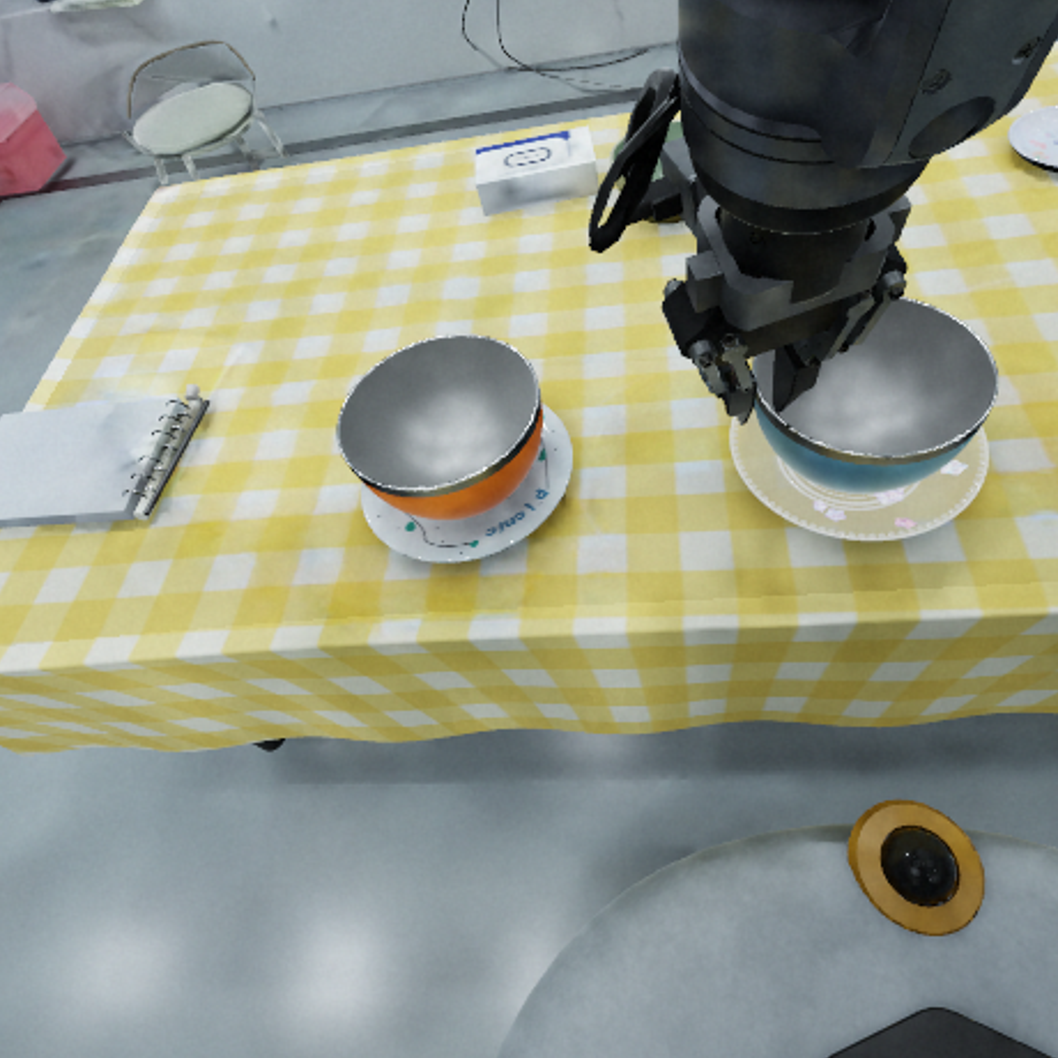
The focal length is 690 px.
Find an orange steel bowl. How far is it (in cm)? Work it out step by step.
Pixel: (422, 403)
Opposite edges: (335, 426), (542, 426)
Size in the image = 542 - 335 = 207 px
Physical size ≈ 12.4 cm
Distance = focal length · physical size / size in the image = 690 · 12.4 / 207 = 41.3 cm
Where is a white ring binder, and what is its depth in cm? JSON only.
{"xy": [125, 458], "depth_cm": 50.2}
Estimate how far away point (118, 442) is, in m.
0.513
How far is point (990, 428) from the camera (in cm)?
41.7
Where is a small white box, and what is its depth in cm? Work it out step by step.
Pixel: (569, 159)
Opposite edges: (476, 183), (595, 159)
Size in the image = √((595 - 476)² + (183 - 159)²) = 121 px
Physical size ≈ 10.7 cm
Distance = focal length · physical size / size in the image = 690 · 10.7 / 121 = 61.0 cm
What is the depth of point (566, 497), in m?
0.437
